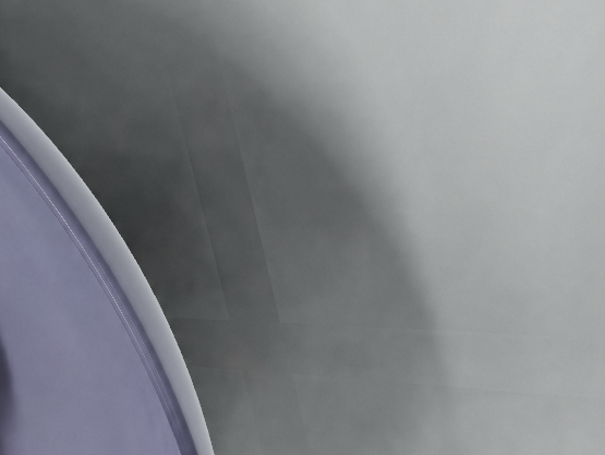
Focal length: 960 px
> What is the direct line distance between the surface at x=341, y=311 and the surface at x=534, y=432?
4.1 centimetres
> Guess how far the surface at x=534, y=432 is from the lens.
18.4 centimetres
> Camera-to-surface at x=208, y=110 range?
18.5 centimetres
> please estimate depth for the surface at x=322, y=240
18.6 centimetres
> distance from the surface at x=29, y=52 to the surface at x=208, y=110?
4.3 centimetres
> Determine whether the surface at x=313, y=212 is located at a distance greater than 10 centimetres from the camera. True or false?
true
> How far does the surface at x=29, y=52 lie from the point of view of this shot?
19.7 centimetres
